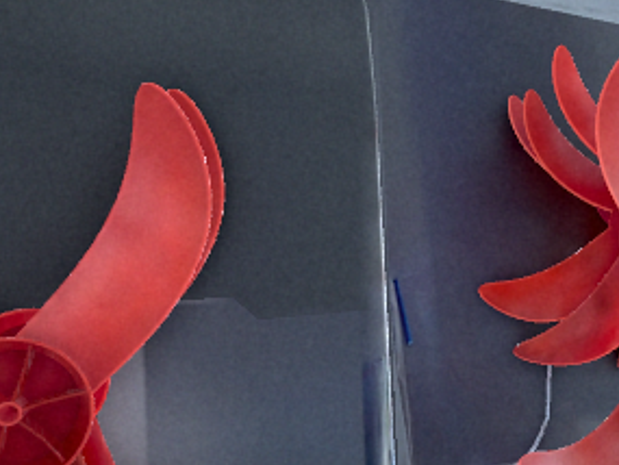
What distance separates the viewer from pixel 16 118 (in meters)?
0.402

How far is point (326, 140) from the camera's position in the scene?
46.0 centimetres

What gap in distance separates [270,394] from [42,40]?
0.265m

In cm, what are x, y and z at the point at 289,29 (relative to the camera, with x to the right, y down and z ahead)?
(-1.2, -14.7, 46.8)

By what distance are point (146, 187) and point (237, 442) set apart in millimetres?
178

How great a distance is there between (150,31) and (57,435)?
261 millimetres

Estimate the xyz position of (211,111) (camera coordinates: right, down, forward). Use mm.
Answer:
(-64, -80, 438)

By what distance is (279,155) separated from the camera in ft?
1.469

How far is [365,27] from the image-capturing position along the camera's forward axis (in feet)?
1.619

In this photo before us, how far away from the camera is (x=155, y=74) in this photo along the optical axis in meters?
0.430

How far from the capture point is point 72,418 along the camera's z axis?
1.156 ft

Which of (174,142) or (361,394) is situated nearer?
(174,142)

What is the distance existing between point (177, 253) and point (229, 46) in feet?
0.532

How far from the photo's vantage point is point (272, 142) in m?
0.448

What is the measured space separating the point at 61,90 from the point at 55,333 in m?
0.160

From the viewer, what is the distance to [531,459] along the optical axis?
34.1 cm

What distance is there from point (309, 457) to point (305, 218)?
17.1 centimetres

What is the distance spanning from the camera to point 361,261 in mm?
456

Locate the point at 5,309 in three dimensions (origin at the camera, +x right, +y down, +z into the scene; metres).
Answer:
(-0.176, 0.047, 0.386)
